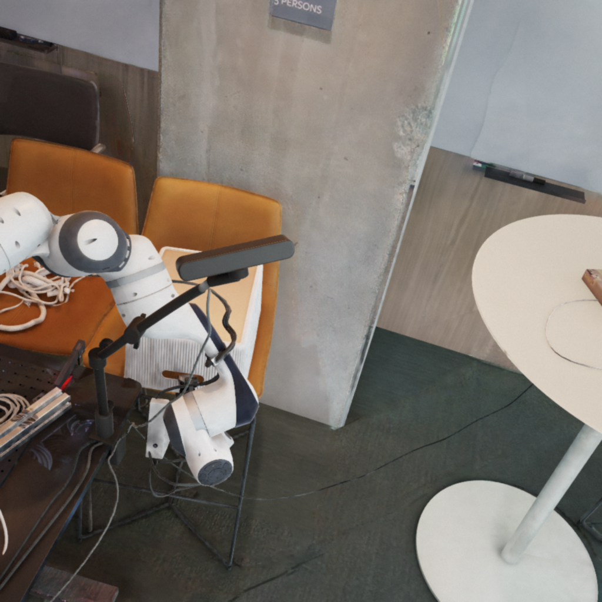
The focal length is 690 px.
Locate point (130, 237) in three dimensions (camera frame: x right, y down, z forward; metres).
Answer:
(-0.297, -0.110, 1.198)

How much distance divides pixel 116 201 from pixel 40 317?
0.385 metres

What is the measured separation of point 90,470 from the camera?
4.363 ft

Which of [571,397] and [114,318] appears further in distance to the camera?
[114,318]

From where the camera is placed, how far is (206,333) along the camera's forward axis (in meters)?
1.294

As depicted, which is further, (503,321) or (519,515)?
(519,515)

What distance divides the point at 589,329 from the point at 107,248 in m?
1.048

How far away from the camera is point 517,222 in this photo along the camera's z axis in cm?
183.2

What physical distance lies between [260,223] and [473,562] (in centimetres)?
128.7

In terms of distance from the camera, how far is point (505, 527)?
2.330 metres

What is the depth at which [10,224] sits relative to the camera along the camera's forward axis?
3.605 feet

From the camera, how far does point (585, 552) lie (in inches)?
90.67

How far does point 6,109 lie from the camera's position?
2592 millimetres

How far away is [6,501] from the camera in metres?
1.256

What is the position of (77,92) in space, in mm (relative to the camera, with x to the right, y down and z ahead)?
(-825, -768, 2541)

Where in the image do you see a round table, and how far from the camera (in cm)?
(468, 545), 225.5 cm

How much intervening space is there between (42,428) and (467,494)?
1570 millimetres

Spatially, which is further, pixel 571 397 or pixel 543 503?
pixel 543 503

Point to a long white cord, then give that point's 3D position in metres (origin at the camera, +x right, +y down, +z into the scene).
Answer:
(62, 299), at (-0.619, -0.004, 1.785)
